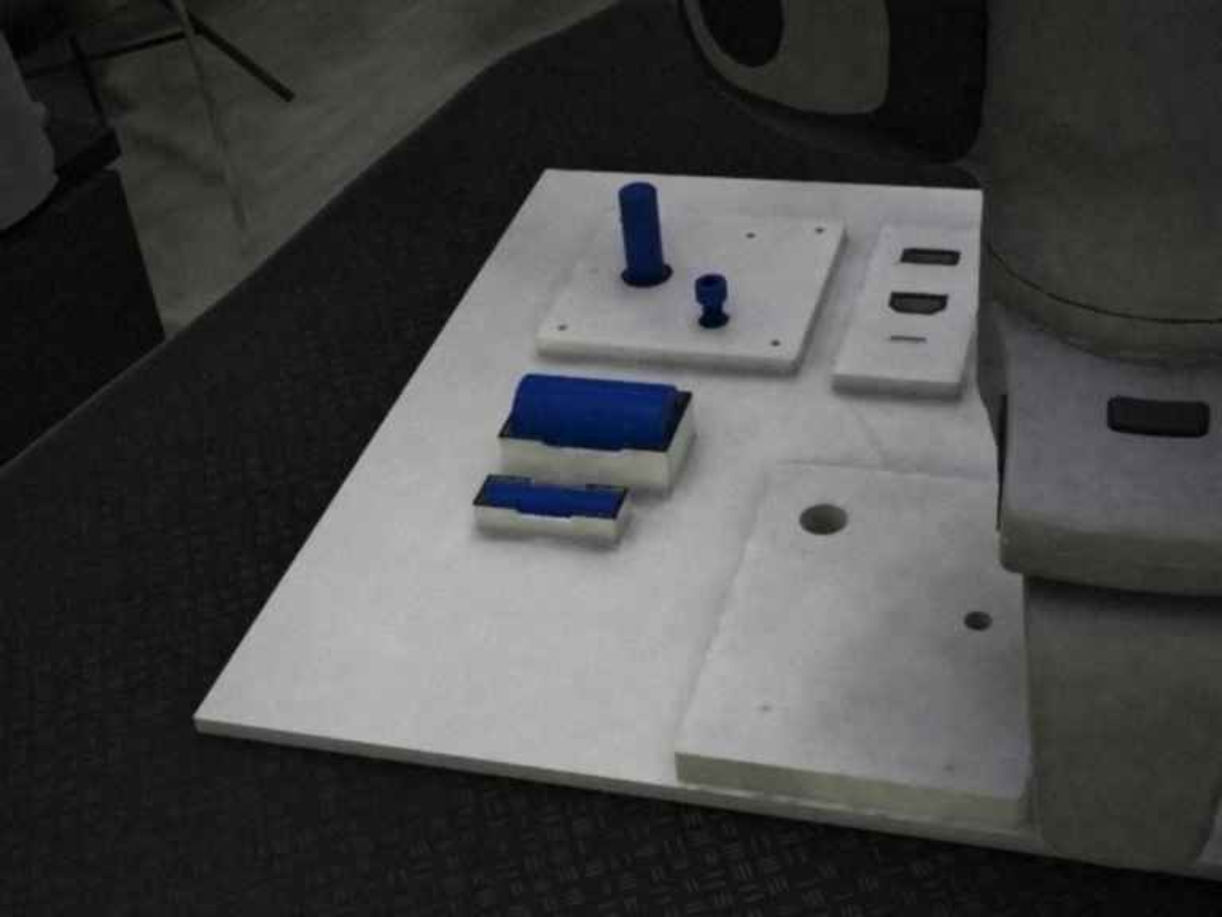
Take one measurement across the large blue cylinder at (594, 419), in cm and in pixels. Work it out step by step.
Real size ≈ 2.7 cm
Endpoints: (592, 448), (598, 379)
Size in pixels = √((598 - 592)² + (448 - 379)²) = 69 px
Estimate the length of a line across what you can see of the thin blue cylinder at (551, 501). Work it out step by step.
Real size ≈ 4.9 cm
Endpoints: (485, 495), (615, 508)
Size in pixels = √((615 - 485)² + (508 - 495)²) = 131 px
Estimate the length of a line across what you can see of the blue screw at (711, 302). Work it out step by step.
Real size ≈ 2.1 cm
Endpoints: (711, 273), (711, 326)
Size in pixels = 326 - 273 = 53 px
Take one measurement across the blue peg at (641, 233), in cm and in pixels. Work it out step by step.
Real size ≈ 4.4 cm
Endpoints: (636, 183), (646, 284)
Size in pixels = √((646 - 636)² + (284 - 183)²) = 101 px
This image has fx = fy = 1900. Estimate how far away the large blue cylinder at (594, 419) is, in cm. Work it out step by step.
Distance = focal length · real size / size in pixels = 1900 · 2.7 / 69 = 74.3 cm
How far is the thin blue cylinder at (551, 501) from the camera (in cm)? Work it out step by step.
Distance = focal length · real size / size in pixels = 1900 · 4.9 / 131 = 71.1 cm
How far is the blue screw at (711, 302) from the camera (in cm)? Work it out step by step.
Distance = focal length · real size / size in pixels = 1900 · 2.1 / 53 = 75.3 cm
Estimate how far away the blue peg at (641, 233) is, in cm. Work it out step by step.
Distance = focal length · real size / size in pixels = 1900 · 4.4 / 101 = 82.8 cm
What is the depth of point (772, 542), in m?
0.653
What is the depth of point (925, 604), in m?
0.619
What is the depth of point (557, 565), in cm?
67.6
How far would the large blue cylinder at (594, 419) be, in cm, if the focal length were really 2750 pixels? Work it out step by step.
Distance = focal length · real size / size in pixels = 2750 · 2.7 / 69 = 107.6 cm
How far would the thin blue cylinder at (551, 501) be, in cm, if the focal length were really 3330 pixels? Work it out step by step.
Distance = focal length · real size / size in pixels = 3330 · 4.9 / 131 = 124.6 cm
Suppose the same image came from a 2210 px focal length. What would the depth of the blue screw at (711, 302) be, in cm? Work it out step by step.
Distance = focal length · real size / size in pixels = 2210 · 2.1 / 53 = 87.6 cm
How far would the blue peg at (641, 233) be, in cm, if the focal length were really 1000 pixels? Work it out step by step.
Distance = focal length · real size / size in pixels = 1000 · 4.4 / 101 = 43.6 cm
